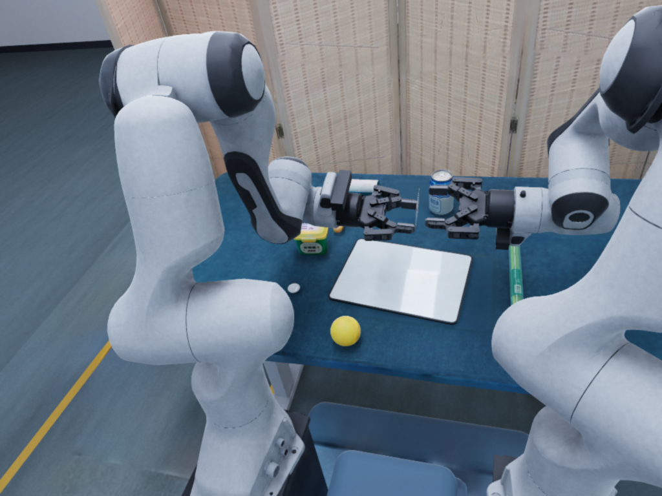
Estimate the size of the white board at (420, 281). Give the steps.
Actual size ≈ 30.0 cm
Edges: (343, 266), (465, 290)
Size in pixels = sqrt((465 - 343)^2 + (290 - 266)^2) = 124 px
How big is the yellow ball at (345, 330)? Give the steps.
Actual size ≈ 6.2 cm
Edges: (345, 315), (345, 346)
Size in pixels = 346 - 315 = 31 px
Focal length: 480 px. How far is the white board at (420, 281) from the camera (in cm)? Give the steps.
Distance from the camera = focal length * actual size / size in pixels = 480 * 30.0 / 124 = 116.1 cm
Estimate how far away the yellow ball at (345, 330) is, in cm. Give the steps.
Distance from the camera = focal length * actual size / size in pixels = 480 * 6.2 / 31 = 96.0 cm
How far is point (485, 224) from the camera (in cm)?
94.4
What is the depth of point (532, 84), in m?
1.341
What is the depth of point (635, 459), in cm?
46.3
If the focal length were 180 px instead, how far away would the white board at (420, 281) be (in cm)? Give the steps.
Distance from the camera = focal length * actual size / size in pixels = 180 * 30.0 / 124 = 43.5 cm
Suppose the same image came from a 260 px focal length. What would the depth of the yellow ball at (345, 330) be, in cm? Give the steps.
Distance from the camera = focal length * actual size / size in pixels = 260 * 6.2 / 31 = 52.0 cm
